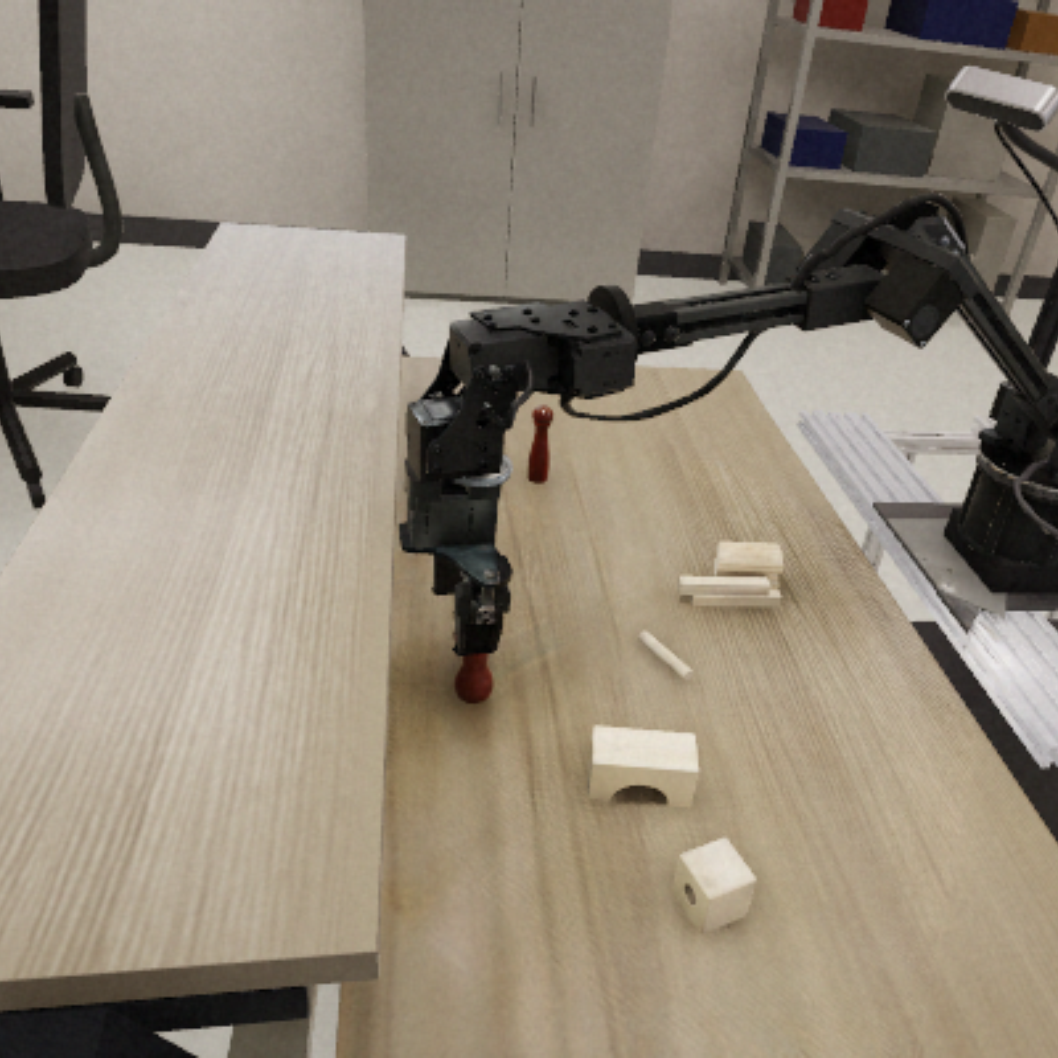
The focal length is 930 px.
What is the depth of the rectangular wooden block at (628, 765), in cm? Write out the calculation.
Physical size ≈ 6.2 cm
Opposite edges: (587, 762), (697, 771)
Size in pixels = √((697 - 587)² + (771 - 762)²) = 110 px
Distance = focal length · physical size / size in pixels = 930 · 6.2 / 110 = 52.4 cm
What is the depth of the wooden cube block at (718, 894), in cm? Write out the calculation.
Physical size ≈ 4.1 cm
Opposite edges: (698, 848), (730, 922)
Size in pixels = √((730 - 698)² + (922 - 848)²) = 81 px
Distance = focal length · physical size / size in pixels = 930 · 4.1 / 81 = 47.1 cm
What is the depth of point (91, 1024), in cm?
29.0
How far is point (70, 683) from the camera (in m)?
0.388
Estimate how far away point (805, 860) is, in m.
0.519
